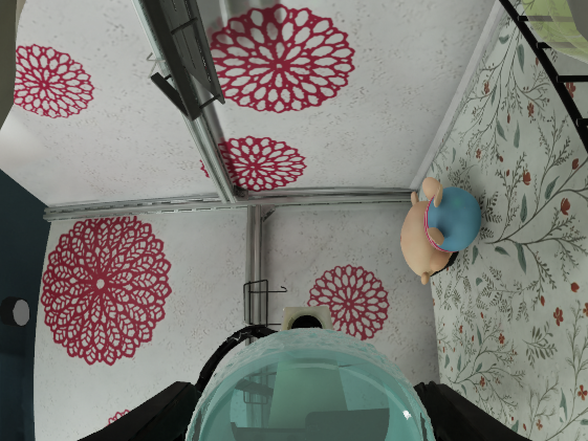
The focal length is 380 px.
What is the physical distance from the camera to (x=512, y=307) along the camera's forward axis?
15.00 inches

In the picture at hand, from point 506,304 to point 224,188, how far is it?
0.56 m

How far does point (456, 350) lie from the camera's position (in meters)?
0.55

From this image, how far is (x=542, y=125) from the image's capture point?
1.012ft

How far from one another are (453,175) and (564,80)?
456 mm

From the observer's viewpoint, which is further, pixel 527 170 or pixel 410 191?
pixel 410 191

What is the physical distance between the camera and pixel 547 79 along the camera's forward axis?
28.8 cm

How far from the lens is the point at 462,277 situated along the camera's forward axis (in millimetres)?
537

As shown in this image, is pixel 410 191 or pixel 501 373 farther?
pixel 410 191

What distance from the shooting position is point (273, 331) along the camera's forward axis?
293mm

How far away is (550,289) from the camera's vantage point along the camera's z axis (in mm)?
303

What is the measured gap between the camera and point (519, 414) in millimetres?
337

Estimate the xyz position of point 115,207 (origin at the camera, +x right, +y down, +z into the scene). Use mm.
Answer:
(-435, -34, 848)

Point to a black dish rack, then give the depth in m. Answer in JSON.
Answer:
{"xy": [586, 139], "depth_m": 0.120}

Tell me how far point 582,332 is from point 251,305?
0.61m

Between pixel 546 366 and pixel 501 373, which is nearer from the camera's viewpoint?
pixel 546 366

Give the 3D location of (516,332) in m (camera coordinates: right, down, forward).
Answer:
(0.256, 0.128, 0.367)

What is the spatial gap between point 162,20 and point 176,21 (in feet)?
0.30

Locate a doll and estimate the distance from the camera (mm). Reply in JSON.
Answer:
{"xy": [433, 222], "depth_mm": 474}
